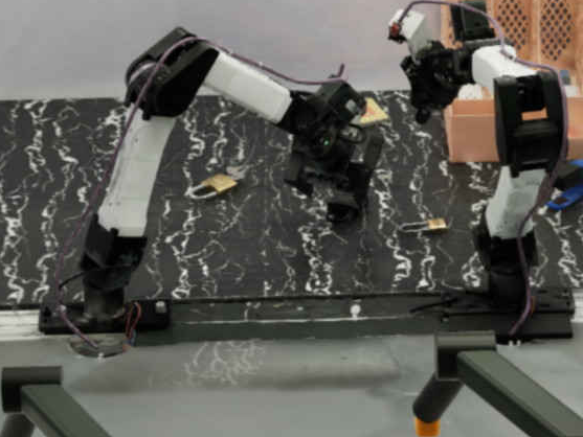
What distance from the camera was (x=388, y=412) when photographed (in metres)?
3.632

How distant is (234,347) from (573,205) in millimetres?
684

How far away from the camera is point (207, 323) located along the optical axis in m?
3.851

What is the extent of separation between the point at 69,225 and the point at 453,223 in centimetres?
62.3

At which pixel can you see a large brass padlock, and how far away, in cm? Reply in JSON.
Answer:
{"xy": [221, 187], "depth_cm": 419.9}

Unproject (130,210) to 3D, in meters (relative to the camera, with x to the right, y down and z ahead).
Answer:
(-0.239, -0.012, 3.773)

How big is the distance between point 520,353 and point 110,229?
636mm

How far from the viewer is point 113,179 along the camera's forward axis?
3780mm

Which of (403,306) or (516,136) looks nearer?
(516,136)

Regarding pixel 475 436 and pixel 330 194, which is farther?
pixel 330 194

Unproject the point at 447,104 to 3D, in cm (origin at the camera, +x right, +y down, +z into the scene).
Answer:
(24.3, -17.9, 396.1)

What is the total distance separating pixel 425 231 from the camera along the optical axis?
4.084m

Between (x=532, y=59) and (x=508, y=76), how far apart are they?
2.976ft

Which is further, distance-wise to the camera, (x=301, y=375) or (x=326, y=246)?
(x=326, y=246)

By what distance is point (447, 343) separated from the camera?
10.076ft

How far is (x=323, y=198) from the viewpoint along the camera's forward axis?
4188 mm

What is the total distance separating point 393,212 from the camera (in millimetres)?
4140

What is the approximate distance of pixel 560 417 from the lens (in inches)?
115.64
